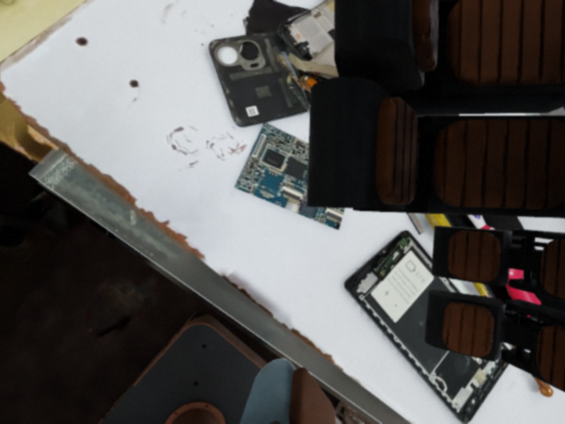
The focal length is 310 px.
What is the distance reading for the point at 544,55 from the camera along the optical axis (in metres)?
0.06

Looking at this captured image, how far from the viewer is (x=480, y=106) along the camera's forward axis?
69 millimetres

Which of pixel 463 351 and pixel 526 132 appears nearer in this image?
pixel 526 132

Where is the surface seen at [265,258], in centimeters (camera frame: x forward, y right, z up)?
(24.4, -1.3, -3.6)

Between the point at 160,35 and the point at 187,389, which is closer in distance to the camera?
the point at 160,35

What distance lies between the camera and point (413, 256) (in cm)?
26.5

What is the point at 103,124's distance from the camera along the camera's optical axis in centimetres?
23.8

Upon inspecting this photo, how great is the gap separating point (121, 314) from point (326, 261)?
1216mm

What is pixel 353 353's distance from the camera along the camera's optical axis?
0.801 feet

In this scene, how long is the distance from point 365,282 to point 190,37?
25.0 centimetres

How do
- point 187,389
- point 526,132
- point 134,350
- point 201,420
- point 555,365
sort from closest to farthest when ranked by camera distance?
point 526,132
point 555,365
point 201,420
point 187,389
point 134,350

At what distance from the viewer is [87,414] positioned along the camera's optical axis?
3.747ft

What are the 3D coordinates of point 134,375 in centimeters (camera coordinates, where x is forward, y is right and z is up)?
(119.2, -55.0, -61.2)

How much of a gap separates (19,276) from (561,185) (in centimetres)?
139.4

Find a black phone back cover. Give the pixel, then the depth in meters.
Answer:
(252,86), 0.264 meters

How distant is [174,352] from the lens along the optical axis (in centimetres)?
98.3

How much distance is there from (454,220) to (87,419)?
55.44 inches

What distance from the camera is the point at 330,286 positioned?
250 mm
